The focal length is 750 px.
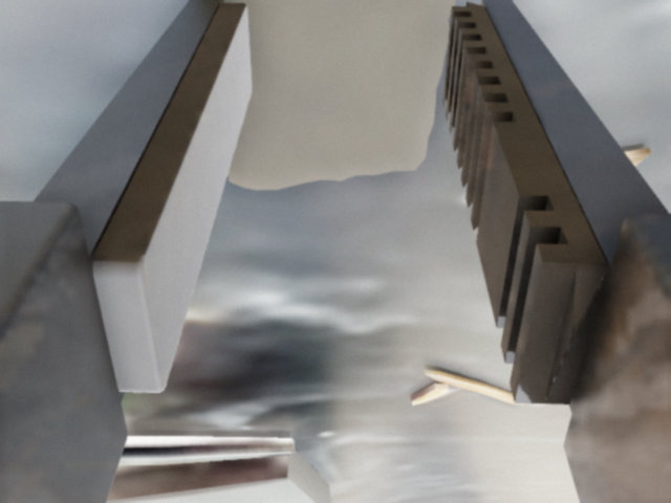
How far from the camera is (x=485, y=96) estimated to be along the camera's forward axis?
0.218 feet

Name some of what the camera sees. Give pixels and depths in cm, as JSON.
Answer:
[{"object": "wood chip", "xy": [444, 389], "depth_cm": 23.2}, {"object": "thin metal rod", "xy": [189, 451], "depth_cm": 24.0}]

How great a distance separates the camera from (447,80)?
0.298 ft

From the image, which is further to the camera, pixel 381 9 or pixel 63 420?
pixel 381 9

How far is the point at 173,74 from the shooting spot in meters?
0.069

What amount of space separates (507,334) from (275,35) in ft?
0.222

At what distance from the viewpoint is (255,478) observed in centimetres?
25.2

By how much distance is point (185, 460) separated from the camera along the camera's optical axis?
24.1 centimetres

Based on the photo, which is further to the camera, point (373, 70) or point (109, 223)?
point (373, 70)

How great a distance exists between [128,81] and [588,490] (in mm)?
51

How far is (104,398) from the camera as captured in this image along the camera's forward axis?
1.90 inches

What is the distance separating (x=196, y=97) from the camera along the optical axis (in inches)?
2.58

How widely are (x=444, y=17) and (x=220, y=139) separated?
5.1cm

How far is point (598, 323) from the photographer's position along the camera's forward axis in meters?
0.046

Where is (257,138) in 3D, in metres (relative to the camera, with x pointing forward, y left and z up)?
(0.124, 0.013, 0.019)

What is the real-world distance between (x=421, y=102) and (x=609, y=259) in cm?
8.3

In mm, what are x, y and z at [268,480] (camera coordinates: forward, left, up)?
(252, 22, -77)

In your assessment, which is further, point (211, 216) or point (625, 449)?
point (211, 216)
